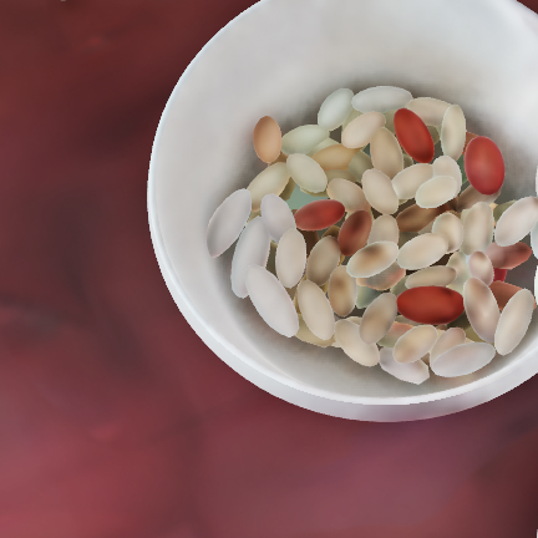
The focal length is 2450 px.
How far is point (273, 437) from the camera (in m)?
0.65
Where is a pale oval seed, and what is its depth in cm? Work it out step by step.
Pixel: (249, 254)
Edge pixels: (240, 297), (260, 216)
Span in pixels = sqrt((260 - 240)**2 + (297 - 216)**2) = 83 px
Actual span ~ 2.3 cm
Distance = focal length * actual span / span in pixels = 2450 * 2.3 / 83 = 67.9 cm
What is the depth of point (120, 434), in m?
0.65
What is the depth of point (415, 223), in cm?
64.9
